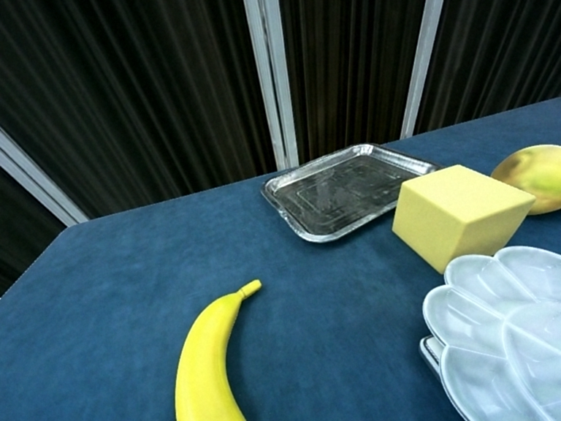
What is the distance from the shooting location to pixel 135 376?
0.177 meters

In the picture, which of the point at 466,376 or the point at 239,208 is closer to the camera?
the point at 466,376

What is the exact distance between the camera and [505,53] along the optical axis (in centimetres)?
51.9

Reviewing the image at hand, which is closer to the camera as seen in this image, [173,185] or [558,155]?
[558,155]

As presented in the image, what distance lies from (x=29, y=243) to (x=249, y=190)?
0.533 metres

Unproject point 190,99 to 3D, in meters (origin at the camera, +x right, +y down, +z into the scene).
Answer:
(-0.174, -0.215, 0.400)

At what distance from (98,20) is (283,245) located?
1.429 feet

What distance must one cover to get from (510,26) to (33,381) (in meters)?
1.013

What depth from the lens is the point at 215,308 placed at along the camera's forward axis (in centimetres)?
18.4

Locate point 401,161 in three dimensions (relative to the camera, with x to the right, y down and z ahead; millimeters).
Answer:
(211, -85, 362)

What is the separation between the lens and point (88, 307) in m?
0.240

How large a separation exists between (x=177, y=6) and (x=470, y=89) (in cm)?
73.9

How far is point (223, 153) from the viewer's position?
1.558 feet

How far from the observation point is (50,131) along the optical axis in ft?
1.216

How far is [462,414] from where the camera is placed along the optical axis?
0.112 m

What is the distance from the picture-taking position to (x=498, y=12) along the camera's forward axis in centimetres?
48.4

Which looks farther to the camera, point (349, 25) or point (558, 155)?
point (349, 25)
